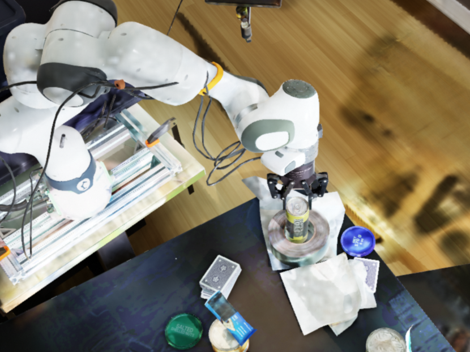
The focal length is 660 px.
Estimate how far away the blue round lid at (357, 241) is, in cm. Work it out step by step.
Actual size ≈ 8.7 cm
Endpoints: (340, 241), (375, 241)
Size in the image = 375 - 340 = 35 px
Depth = focal length · actual size / size in the image = 660 · 8.7 / 35 = 164.1 cm
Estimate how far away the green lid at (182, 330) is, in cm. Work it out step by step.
Actual size ≈ 8.7 cm
Endpoints: (166, 339), (200, 322)
Size in the image = √((200 - 166)² + (339 - 322)²) = 38 px
Depth = focal length · actual size / size in the image = 660 · 8.7 / 38 = 151.1 cm
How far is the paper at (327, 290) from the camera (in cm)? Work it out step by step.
Actual size ≈ 16.3 cm
Endpoints: (291, 304), (355, 280)
Size in the image = √((355 - 291)² + (304 - 280)²) = 68 px
Depth = focal length · actual size / size in the image = 660 · 16.3 / 68 = 158.2 cm
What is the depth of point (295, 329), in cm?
152.6
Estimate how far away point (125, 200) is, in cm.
168.5
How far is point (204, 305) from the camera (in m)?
1.58
